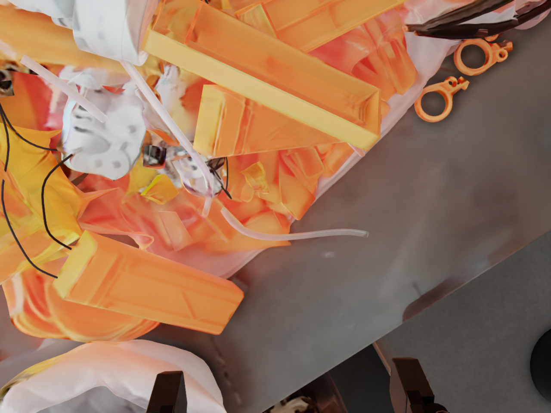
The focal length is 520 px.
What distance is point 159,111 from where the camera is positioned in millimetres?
232

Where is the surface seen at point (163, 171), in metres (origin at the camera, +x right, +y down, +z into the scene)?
(-0.064, -0.020, 0.298)

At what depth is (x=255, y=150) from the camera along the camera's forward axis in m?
0.255

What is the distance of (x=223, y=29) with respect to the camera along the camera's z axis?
0.234 m

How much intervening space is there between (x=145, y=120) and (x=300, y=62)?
0.078 meters

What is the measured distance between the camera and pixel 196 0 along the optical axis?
0.225 metres

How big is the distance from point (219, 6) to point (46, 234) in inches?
5.72

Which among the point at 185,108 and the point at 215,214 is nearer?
the point at 185,108

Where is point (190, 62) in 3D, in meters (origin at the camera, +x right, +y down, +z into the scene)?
(-0.035, -0.059, 0.213)

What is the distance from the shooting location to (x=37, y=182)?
10.76 inches

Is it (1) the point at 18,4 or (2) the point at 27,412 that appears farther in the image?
(2) the point at 27,412

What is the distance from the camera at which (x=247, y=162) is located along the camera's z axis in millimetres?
305

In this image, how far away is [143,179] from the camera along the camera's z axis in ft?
0.980

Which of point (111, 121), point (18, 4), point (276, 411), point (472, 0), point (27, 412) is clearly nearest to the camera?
point (18, 4)

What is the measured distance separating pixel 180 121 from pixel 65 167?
0.070 metres

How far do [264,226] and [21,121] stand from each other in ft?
0.491

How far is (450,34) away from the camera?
282 mm
